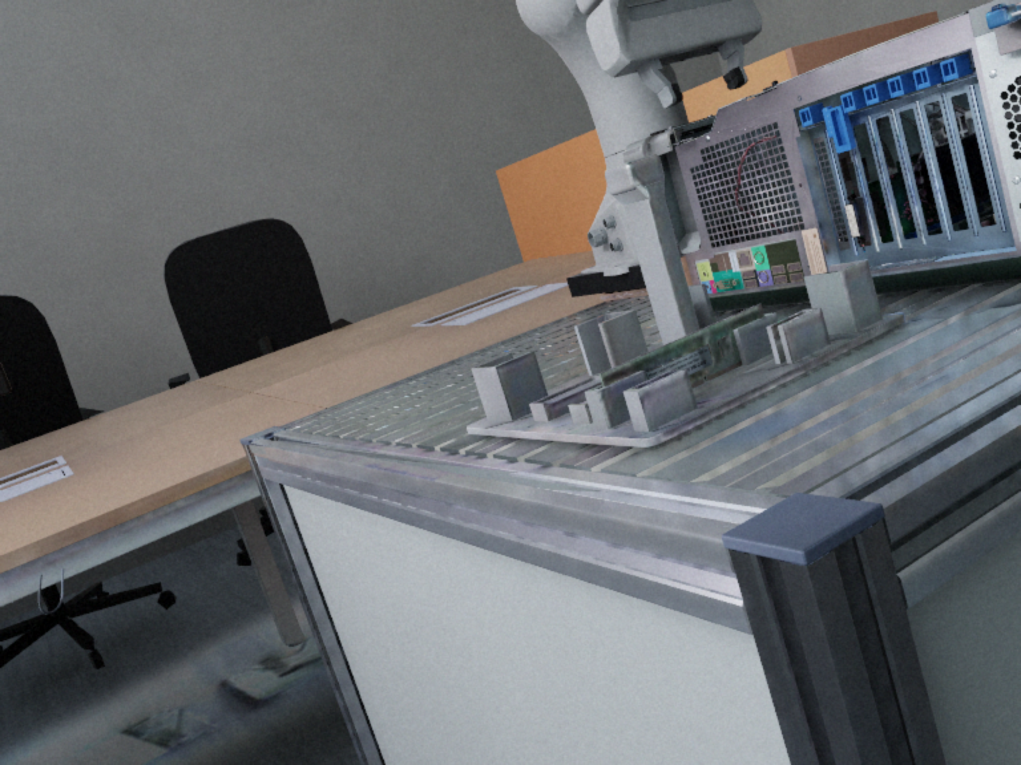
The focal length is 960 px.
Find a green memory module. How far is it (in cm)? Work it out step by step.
Position in the image: (709, 349)
Endpoints: (679, 338), (699, 385)
Apparent size = sqrt((699 - 679)**2 + (385 - 338)**2) = 51 px
Physical size ~ 3.1 cm
Distance = focal length * physical size / apparent size = 960 * 3.1 / 51 = 58.4 cm
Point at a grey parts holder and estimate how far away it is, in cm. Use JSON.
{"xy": [759, 344], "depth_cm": 59.6}
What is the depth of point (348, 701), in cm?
103.4
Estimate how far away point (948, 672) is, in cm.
37.4
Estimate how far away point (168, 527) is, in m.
1.31
